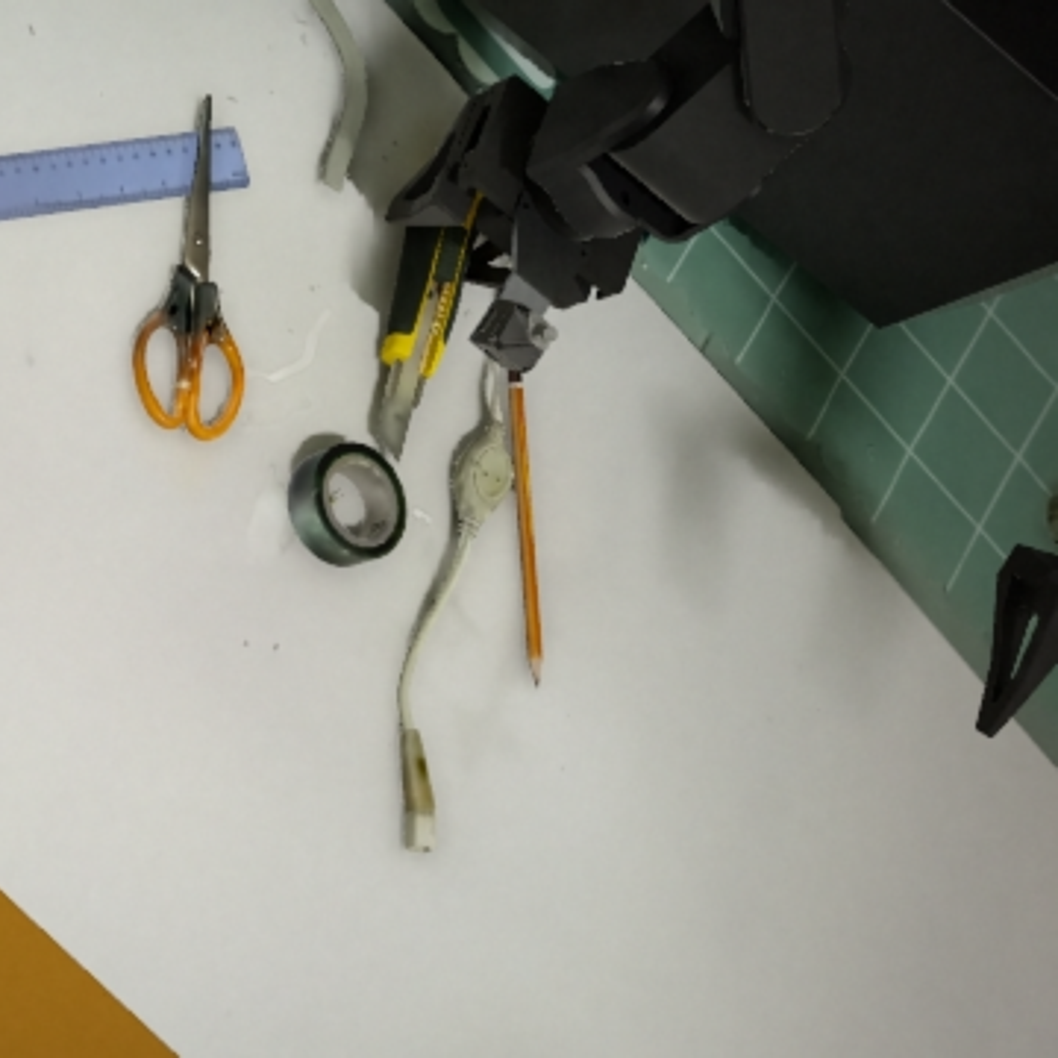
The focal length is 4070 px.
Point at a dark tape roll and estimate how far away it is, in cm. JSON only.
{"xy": [386, 483], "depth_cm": 194.2}
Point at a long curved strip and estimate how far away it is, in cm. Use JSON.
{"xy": [330, 177], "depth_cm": 198.3}
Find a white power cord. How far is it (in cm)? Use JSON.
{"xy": [489, 459], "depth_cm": 198.8}
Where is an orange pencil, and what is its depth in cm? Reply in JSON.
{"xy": [524, 548], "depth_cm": 200.5}
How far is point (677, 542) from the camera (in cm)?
207.6
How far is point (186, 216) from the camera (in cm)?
193.5
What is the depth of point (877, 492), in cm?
217.7
